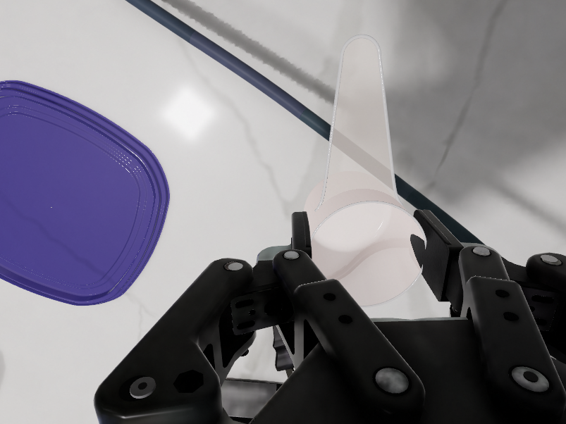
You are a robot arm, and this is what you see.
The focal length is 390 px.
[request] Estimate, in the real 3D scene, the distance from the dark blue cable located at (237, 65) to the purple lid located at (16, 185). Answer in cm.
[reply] 21.2 cm
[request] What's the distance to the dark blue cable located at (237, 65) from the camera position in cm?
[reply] 23.6 cm
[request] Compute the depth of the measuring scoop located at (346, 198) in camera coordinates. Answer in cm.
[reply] 15.0 cm
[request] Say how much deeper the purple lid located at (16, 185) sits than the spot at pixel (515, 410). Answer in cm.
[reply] 24.4 cm
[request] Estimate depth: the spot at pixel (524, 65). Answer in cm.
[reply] 27.7 cm
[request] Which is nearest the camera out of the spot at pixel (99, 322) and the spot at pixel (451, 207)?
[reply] the spot at pixel (451, 207)
